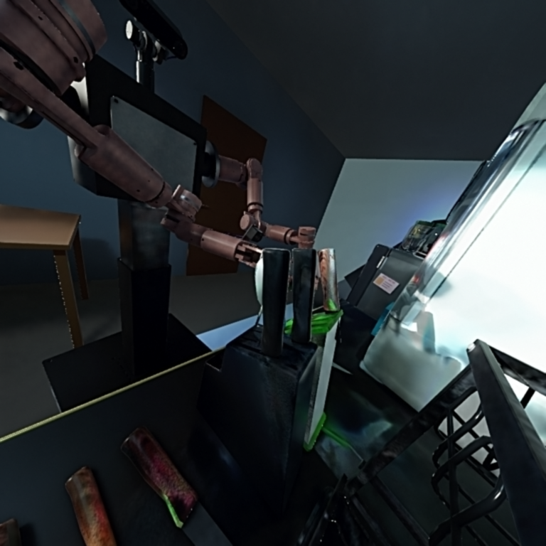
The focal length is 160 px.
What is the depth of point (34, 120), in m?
0.317
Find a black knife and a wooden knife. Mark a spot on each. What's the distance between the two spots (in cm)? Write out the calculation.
Black knife: at (276, 281), depth: about 14.5 cm
Wooden knife: at (90, 496), depth: about 16.9 cm
Gap across the image: about 29.8 cm
Depth gap = 16.9 - 14.5 = 2.4 cm
Total distance = sqrt(gap across the image^2 + depth gap^2) = sqrt(29.8^2 + 2.4^2) = 29.9 cm
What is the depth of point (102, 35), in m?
0.202
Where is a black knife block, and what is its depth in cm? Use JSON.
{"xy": [272, 398], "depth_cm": 16.7}
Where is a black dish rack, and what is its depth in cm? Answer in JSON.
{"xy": [488, 365], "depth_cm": 10.1}
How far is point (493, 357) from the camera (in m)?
0.110
